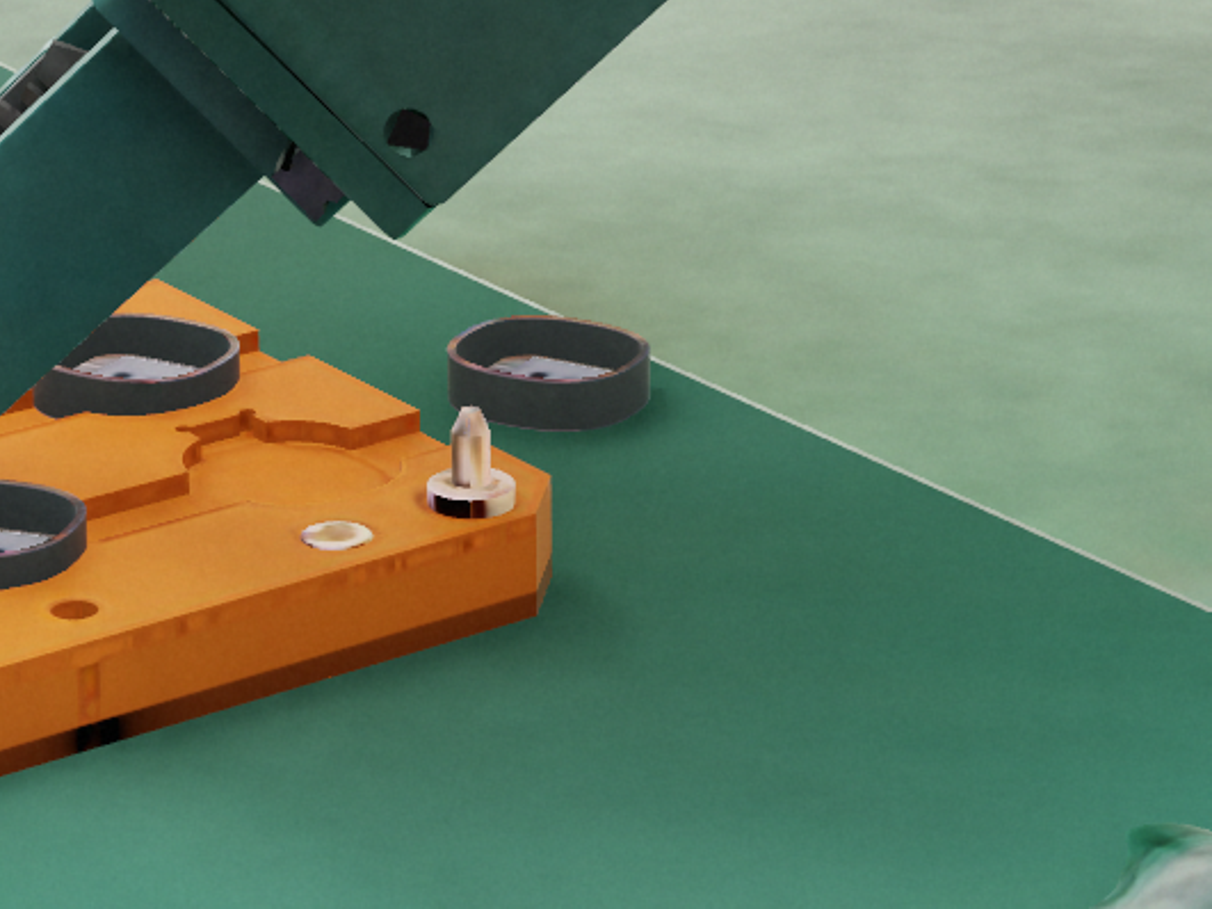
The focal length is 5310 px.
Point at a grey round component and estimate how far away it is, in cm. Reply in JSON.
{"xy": [603, 384], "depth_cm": 75.7}
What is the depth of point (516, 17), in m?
0.57
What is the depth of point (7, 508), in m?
0.69
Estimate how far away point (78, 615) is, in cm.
66.7
